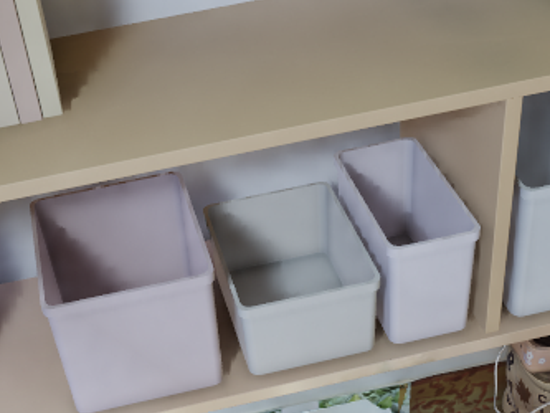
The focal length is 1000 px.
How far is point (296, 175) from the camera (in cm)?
137.7
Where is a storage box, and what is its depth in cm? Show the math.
Position in the image: (279, 294)
Edges: (223, 292), (371, 259)
Size in pixels = √((371 - 223)² + (292 - 259)²) = 152 px
Actual size ≈ 19.1 cm
Distance from the camera = focal length · actual size / size in pixels = 1000 · 19.1 / 152 = 125.7 cm
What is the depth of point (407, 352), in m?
1.194
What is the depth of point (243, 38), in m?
1.126
